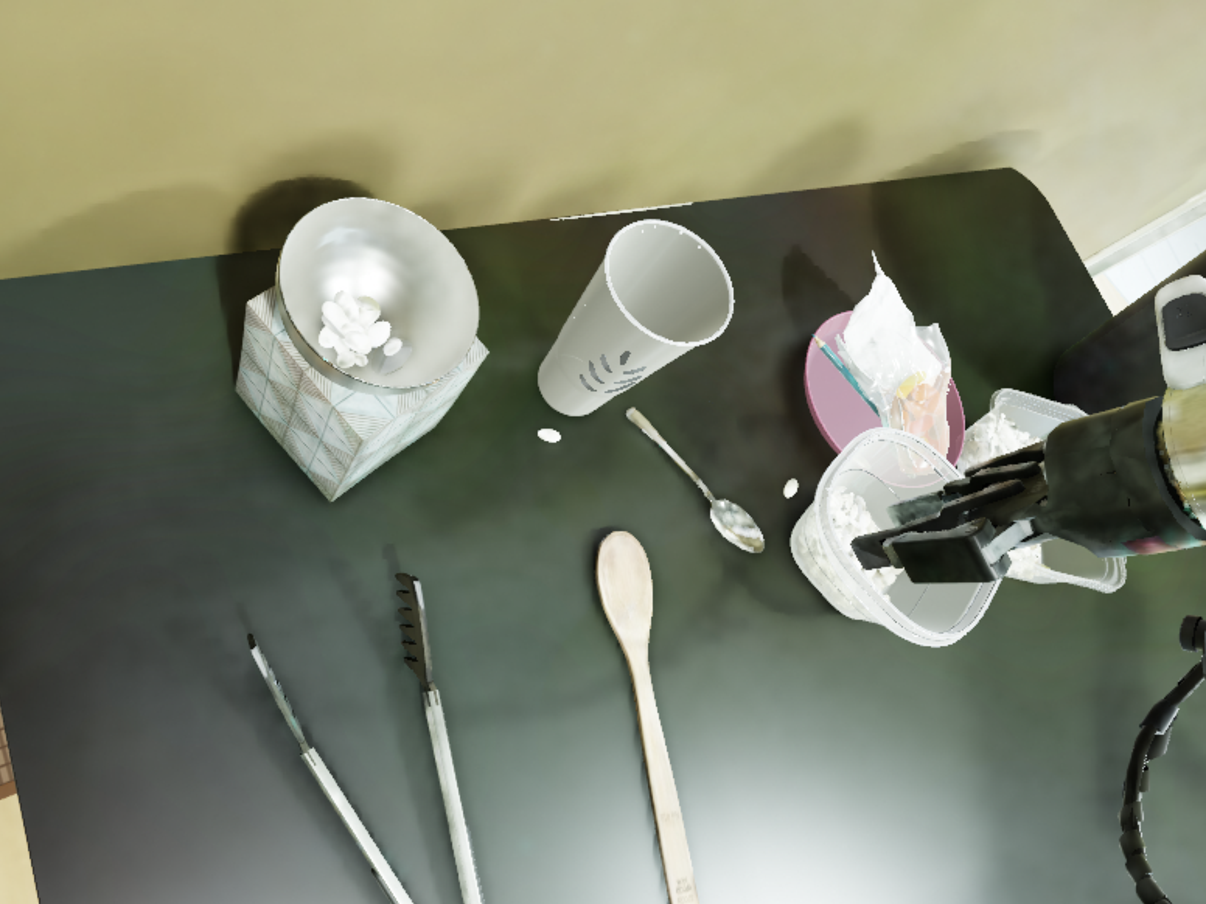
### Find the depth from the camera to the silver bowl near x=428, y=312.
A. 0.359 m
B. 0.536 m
B.

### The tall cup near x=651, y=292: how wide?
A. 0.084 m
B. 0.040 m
A.

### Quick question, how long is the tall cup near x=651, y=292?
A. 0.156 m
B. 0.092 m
A.

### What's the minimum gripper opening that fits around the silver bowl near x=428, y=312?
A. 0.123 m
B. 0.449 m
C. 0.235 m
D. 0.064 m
A.

